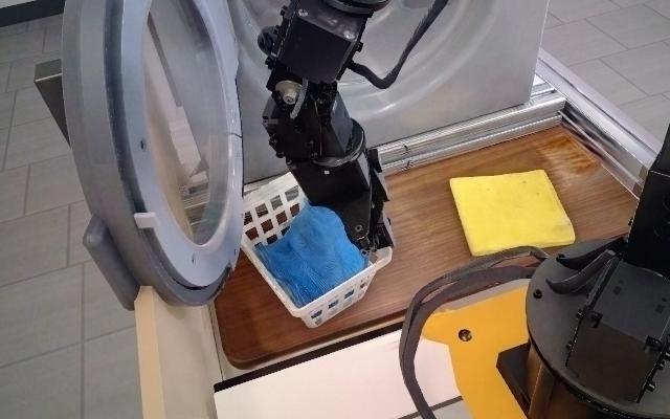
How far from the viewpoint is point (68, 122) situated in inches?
9.98

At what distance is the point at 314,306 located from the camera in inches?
17.34

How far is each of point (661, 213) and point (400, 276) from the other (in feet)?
1.084

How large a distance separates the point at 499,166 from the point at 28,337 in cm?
148.1

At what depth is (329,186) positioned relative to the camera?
37.9 cm

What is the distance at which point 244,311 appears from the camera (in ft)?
1.696

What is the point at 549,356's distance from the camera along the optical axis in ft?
0.839

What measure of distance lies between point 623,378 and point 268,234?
382 millimetres

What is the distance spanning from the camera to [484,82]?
595 mm

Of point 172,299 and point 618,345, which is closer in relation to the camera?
point 618,345

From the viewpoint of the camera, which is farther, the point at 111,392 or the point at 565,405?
the point at 111,392

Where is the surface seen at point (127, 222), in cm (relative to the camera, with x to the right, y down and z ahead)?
(-9.8, 0.6, 26.3)

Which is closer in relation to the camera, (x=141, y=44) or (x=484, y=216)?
(x=141, y=44)

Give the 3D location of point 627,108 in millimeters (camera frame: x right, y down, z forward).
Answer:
(1076, -372, 2046)

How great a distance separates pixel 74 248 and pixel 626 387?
1.854m

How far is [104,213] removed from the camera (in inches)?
10.28

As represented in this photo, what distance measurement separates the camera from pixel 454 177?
0.616 metres

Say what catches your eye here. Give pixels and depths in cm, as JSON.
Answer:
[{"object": "white basket", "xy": [325, 300], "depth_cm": 44.4}, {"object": "washing machine door", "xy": [128, 155], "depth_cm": 26.3}, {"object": "yellow cloth", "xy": [523, 213], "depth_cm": 56.1}]
